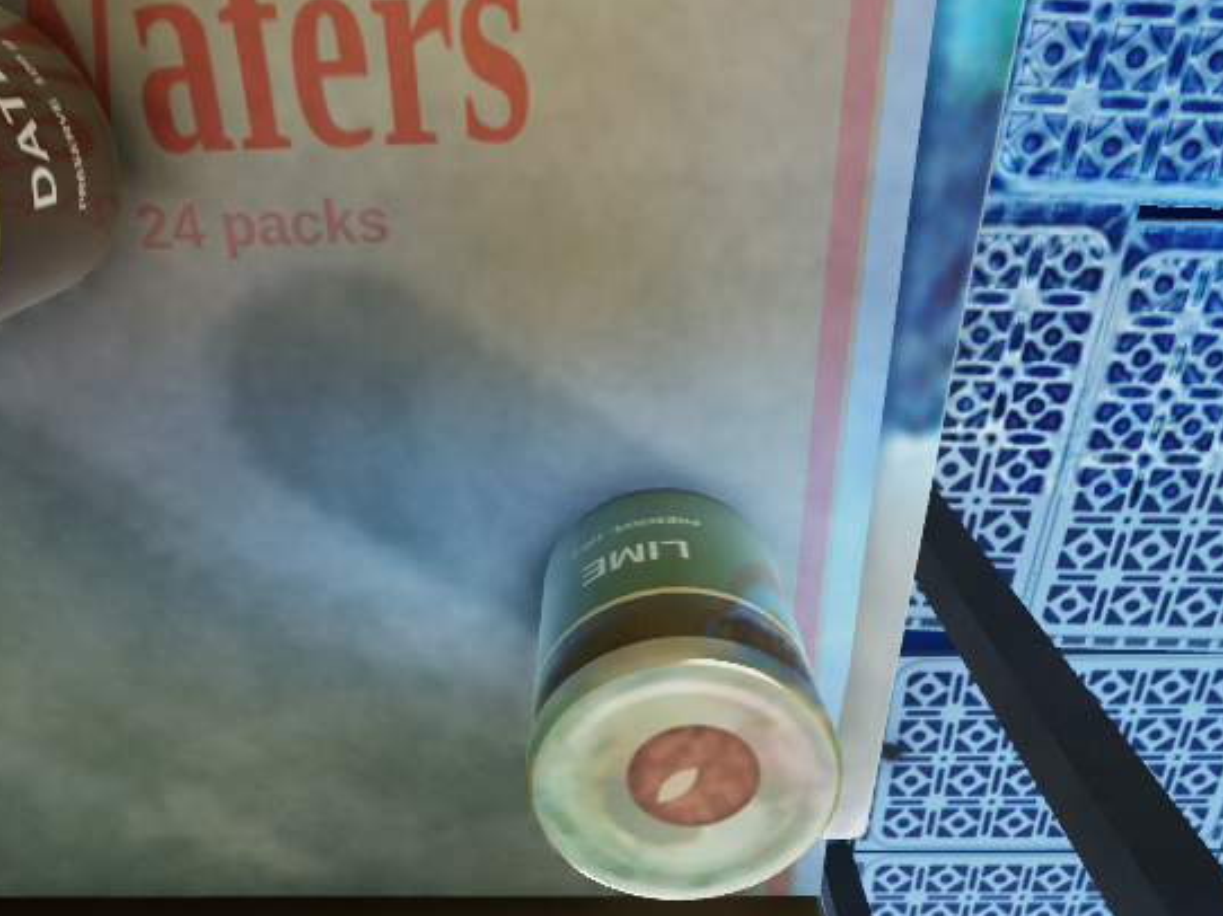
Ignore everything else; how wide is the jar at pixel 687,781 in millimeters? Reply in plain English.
The jar at pixel 687,781 is approximately 46 mm in width.
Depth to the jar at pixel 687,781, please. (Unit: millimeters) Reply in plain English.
The camera is separated from the jar at pixel 687,781 by 146 mm.
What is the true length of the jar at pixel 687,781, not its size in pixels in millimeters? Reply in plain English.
Measured along its longest side, the jar at pixel 687,781 is about 73 mm.
